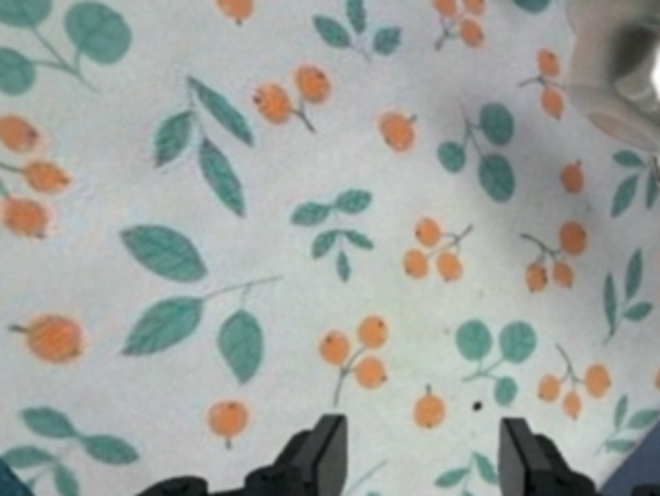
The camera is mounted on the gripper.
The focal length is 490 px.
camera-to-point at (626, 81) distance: 23.2cm
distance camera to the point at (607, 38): 24.0cm
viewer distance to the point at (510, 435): 12.0cm
